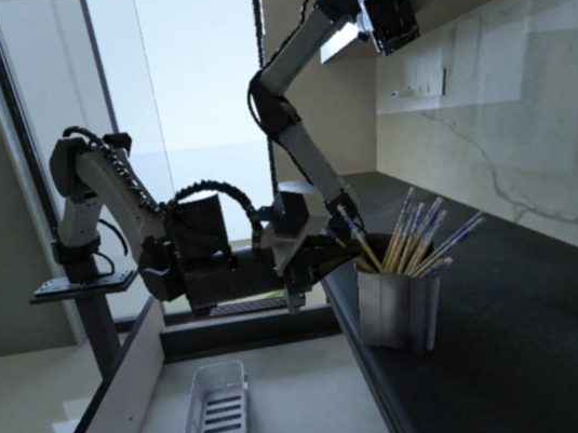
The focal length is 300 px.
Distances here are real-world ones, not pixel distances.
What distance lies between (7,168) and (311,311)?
170.2 cm

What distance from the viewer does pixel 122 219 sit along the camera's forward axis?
39.6cm

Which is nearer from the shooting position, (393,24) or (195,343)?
(393,24)

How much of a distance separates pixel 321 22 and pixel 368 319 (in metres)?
0.55

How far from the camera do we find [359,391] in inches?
24.16

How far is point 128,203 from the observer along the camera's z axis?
391 mm

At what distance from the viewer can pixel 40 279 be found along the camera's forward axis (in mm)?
1660

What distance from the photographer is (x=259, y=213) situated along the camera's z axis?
27.0 centimetres

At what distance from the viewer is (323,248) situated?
13.42 inches

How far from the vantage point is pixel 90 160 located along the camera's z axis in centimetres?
40.5

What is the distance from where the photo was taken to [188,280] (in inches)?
12.61

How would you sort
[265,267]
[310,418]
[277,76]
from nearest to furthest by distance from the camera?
[265,267] → [310,418] → [277,76]

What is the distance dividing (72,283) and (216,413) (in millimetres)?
429

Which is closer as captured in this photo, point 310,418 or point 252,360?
point 310,418

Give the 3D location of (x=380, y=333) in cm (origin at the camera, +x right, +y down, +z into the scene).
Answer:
(13.4, 17.0, 45.2)

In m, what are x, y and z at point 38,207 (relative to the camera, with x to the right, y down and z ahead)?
(-1.331, -0.047, 1.562)

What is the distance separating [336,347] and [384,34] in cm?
66.4

